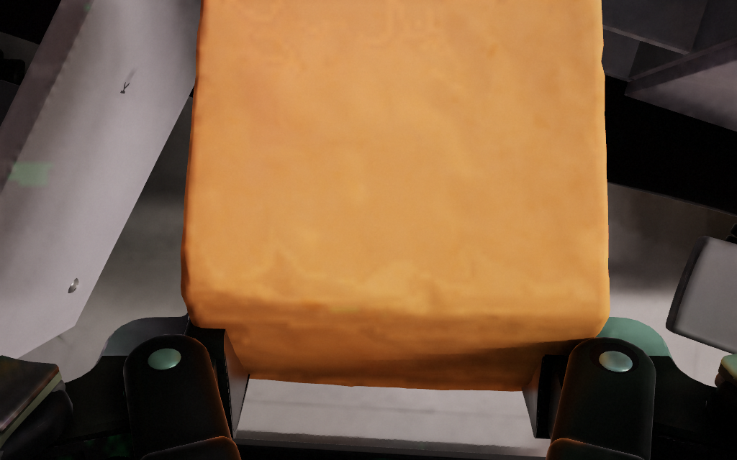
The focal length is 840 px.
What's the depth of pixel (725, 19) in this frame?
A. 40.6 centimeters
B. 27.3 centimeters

A

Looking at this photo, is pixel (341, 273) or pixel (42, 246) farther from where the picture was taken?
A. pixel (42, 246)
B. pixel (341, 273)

A

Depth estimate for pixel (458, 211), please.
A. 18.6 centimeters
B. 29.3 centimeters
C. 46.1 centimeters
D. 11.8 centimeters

D

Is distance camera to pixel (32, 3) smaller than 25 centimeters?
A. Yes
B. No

B

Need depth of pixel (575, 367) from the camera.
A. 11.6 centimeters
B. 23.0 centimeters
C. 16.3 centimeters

A

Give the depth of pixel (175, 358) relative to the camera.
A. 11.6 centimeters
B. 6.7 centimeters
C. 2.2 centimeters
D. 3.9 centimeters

A

